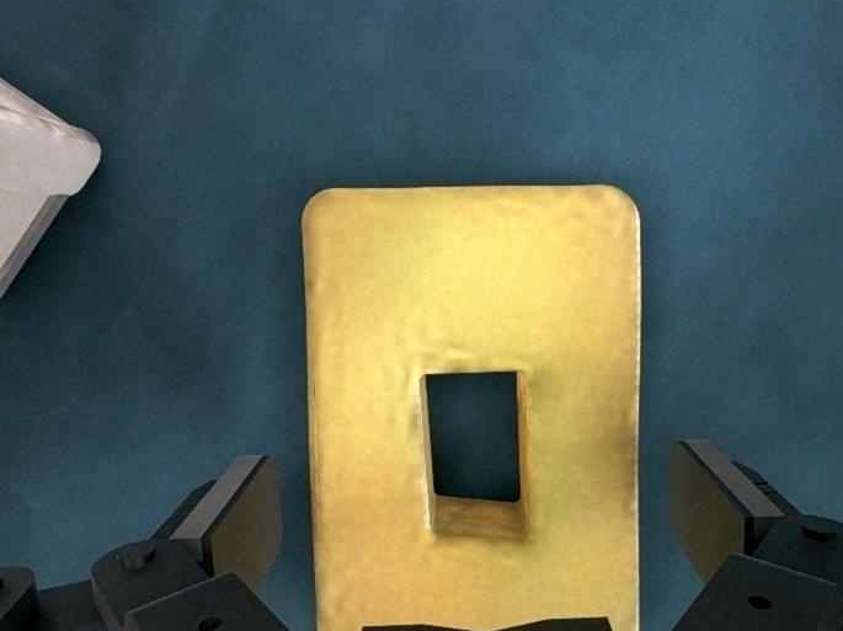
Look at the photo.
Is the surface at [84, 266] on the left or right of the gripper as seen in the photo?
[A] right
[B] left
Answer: B
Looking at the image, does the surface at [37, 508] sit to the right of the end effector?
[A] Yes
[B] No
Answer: B
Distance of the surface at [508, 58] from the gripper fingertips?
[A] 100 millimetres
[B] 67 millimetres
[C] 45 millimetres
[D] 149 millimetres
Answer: A
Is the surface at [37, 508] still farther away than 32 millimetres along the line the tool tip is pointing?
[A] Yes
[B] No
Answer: B
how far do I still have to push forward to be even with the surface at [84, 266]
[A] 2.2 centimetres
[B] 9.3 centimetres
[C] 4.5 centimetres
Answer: A
